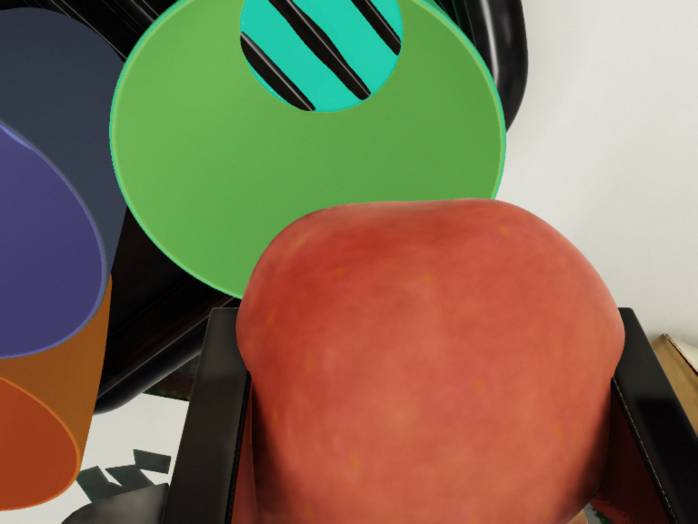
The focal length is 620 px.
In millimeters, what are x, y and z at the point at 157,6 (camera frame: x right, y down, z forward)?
(-56, -74, 179)

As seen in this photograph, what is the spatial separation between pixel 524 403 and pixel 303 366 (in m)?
0.025

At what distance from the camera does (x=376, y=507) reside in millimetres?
65

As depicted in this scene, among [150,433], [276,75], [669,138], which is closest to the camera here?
[276,75]

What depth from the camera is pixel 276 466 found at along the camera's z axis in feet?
0.231

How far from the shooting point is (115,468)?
33.4cm

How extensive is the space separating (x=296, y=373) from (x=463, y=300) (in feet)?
0.066

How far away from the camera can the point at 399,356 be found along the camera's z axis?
0.213 ft

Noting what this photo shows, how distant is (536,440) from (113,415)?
280 mm

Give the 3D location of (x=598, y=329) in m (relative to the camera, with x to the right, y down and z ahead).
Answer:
(0.030, 0.008, 0.075)

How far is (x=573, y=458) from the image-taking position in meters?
0.070

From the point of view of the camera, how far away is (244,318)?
78 mm

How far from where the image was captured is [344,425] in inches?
2.55

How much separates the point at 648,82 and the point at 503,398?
170mm

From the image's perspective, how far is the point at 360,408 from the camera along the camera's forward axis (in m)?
0.064

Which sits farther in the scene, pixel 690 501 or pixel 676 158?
pixel 676 158

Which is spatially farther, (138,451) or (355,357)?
(138,451)

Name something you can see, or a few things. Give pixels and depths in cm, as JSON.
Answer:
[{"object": "light red toy", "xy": [412, 357], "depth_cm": 6.5}]
